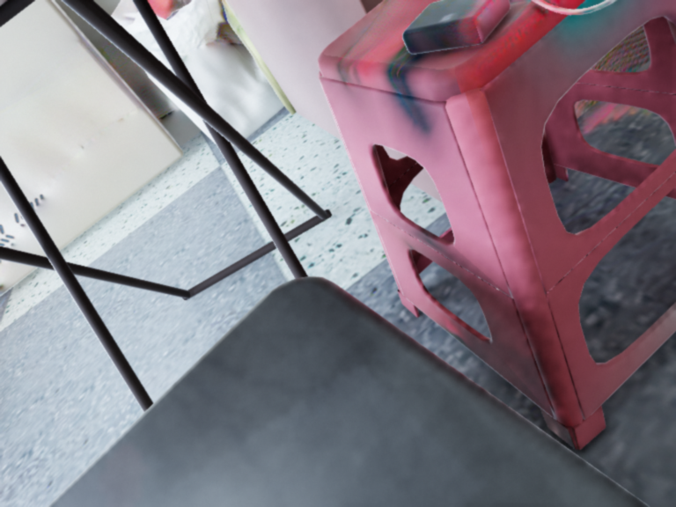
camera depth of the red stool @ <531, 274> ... 17.1 inches
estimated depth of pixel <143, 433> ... 19.3 inches
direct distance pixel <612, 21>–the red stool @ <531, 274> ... 8.6 inches
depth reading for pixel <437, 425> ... 13.3 inches
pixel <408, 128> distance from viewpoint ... 17.1 inches
